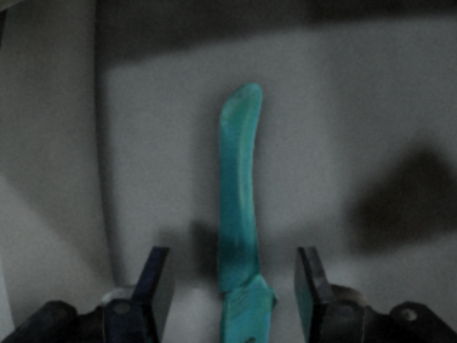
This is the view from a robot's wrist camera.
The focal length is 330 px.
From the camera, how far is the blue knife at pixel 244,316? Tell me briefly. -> Depth: 145 millimeters.
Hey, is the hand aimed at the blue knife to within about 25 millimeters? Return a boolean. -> False
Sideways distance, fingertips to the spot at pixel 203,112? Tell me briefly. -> Best guess: 17 millimeters left.
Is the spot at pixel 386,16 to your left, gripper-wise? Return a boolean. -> False
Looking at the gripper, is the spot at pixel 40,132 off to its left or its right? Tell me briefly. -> Confirmed: left.
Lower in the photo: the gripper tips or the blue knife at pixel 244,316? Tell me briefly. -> The blue knife at pixel 244,316 is lower in the photo.
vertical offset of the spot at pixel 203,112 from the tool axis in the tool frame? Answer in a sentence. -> Move the gripper 56 millimeters up.
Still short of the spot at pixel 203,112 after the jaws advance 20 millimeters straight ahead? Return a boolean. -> True
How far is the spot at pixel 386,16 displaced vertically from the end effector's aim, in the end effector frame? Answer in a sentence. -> It's 115 millimeters up.
